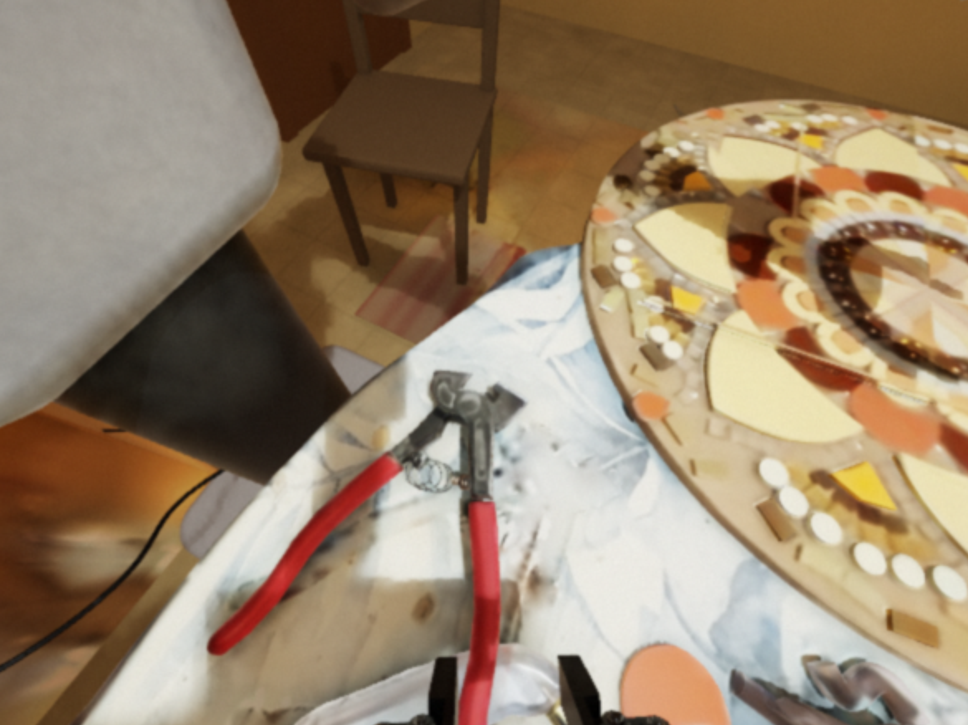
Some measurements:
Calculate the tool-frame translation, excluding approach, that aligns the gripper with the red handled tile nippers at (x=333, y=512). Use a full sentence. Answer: In the plane perpendicular to the gripper's axis, the tool must move to align with the red handled tile nippers at (x=333, y=512) by 8.8 cm to the left and 3.6 cm up.
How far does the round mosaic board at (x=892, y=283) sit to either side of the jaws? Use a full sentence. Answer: The sideways correction needed to align the end effector with the round mosaic board at (x=892, y=283) is 31.3 cm to the right.
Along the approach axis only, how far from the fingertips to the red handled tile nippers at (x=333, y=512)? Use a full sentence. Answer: The remaining forward travel before the fingers are even with the red handled tile nippers at (x=333, y=512) is 8.0 cm.
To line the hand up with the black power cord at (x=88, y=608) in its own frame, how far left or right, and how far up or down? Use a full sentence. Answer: In gripper coordinates, pointing the fingers straight at the black power cord at (x=88, y=608) calls for a shift of 36.6 cm to the left and 8.8 cm down.
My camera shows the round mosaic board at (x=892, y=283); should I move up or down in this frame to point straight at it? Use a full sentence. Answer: In image space, the end effector points at the round mosaic board at (x=892, y=283) after moving up.
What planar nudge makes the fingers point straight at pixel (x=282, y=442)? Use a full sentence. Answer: The end effector points straight at pixel (x=282, y=442) after shifting 15.5 cm to the left and 6.8 cm up.
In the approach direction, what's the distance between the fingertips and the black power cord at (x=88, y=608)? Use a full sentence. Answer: Moving straight along its axis, the tool tip reaches the level of the black power cord after 24.4 cm.
